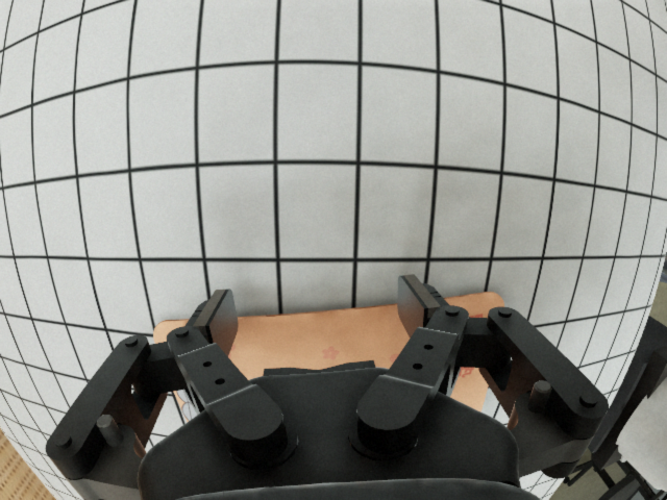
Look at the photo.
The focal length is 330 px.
what depth is pixel x=547, y=304 at
Use millimeters.
Approximately 180 mm
what depth is pixel x=236, y=186 at
Use millimeters.
Approximately 148 mm
what depth is pixel x=35, y=424 at
Use millimeters.
Approximately 197 mm
